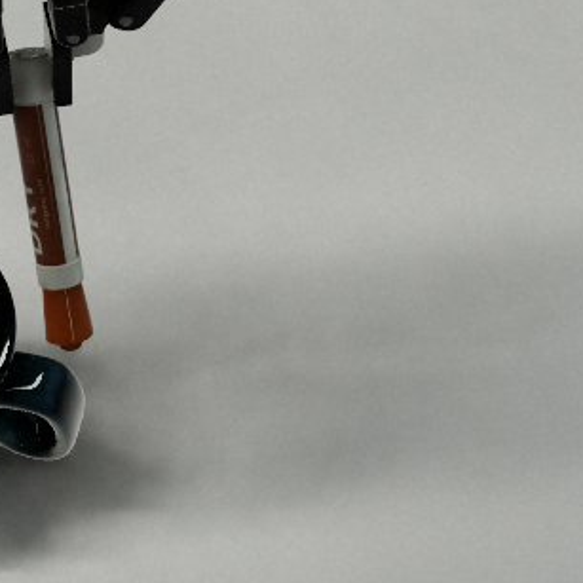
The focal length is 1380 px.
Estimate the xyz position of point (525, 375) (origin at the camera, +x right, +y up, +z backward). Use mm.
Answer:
(116, -41, -704)

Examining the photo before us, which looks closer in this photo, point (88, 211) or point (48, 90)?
point (48, 90)

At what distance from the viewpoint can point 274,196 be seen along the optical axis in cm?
72.5

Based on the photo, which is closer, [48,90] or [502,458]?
[48,90]

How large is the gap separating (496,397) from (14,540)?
0.799 feet

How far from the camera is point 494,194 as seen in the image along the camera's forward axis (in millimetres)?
745

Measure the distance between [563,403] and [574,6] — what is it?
0.246 m

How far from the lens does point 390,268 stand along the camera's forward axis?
2.354ft

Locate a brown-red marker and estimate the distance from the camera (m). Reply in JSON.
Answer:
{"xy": [31, 116], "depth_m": 0.498}

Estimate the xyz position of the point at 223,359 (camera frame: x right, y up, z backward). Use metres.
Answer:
(-0.034, -0.033, -0.684)

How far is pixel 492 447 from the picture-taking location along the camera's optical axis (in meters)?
0.686

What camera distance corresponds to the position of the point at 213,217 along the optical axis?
0.715 m

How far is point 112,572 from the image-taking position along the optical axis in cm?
63.4

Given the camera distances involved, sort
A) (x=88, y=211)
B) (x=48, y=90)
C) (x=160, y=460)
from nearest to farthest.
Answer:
(x=48, y=90) < (x=160, y=460) < (x=88, y=211)

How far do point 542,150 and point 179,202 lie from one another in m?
0.202

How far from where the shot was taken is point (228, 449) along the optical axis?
2.183 feet

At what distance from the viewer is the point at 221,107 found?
74.3cm

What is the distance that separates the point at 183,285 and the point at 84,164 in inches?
3.38
